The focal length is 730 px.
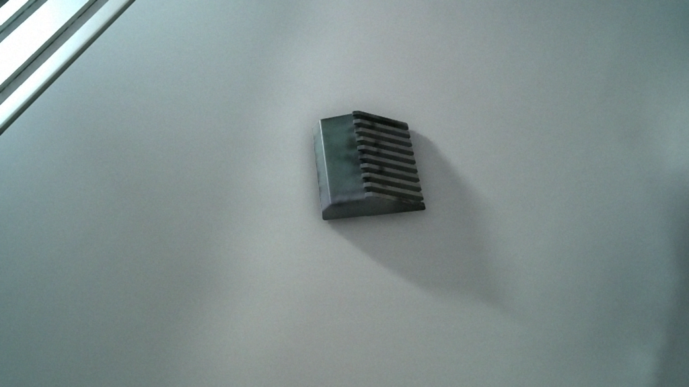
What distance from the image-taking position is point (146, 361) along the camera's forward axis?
27.5 cm

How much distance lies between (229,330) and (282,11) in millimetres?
181

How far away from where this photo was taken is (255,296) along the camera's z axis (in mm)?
290

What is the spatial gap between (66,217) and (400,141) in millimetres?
148

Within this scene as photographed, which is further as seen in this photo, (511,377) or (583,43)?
(583,43)

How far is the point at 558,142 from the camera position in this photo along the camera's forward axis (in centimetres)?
33.0

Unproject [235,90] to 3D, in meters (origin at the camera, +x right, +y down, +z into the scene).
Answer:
(-0.052, -0.050, 0.353)

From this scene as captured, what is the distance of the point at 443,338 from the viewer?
278 mm

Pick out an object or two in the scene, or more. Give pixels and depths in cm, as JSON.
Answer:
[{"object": "dark ridged block", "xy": [363, 155], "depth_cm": 30.9}]

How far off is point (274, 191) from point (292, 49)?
8.7 cm

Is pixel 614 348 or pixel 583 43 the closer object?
pixel 614 348

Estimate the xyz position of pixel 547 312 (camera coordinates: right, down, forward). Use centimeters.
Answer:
(7.8, 4.6, 28.3)

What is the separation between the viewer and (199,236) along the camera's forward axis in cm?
30.7

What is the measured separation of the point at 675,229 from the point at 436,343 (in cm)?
11.3

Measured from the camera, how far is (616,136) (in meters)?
0.33

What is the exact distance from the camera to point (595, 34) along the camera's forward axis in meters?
0.37

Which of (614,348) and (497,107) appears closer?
(614,348)

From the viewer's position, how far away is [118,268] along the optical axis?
29.9 cm
